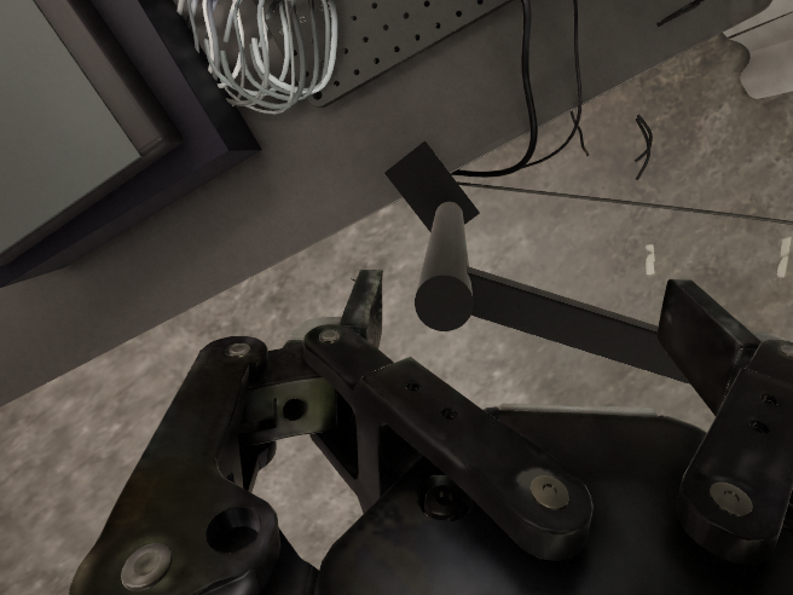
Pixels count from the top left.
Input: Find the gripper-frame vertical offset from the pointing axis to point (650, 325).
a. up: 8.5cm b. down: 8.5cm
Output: b.
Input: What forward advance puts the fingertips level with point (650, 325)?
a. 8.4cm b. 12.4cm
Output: b.
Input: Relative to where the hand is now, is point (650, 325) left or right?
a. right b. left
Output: a.
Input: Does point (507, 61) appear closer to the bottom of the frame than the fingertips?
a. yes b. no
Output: b.
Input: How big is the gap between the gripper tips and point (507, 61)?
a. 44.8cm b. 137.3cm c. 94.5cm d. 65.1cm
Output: a.
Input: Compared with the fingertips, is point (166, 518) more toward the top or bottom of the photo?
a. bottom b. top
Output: a.
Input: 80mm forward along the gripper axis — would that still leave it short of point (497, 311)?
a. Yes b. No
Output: a.
